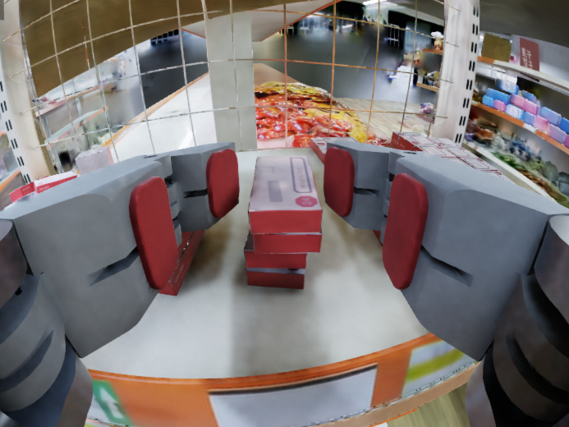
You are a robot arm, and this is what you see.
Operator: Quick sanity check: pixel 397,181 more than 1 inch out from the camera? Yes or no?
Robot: yes
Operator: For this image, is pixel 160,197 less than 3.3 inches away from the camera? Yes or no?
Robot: yes
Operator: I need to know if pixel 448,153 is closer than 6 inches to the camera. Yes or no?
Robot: no
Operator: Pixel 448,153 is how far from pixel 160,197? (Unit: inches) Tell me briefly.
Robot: Straight line: 13.9 inches.
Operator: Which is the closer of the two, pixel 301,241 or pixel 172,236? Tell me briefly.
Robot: Pretty sure it's pixel 172,236.
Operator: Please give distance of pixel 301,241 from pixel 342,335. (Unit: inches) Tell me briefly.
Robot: 2.3 inches
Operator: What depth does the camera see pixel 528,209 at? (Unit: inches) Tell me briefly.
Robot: Pixel 528,209 sits about 1.2 inches away.
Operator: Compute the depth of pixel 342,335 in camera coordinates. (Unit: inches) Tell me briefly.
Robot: 4.9 inches or so.
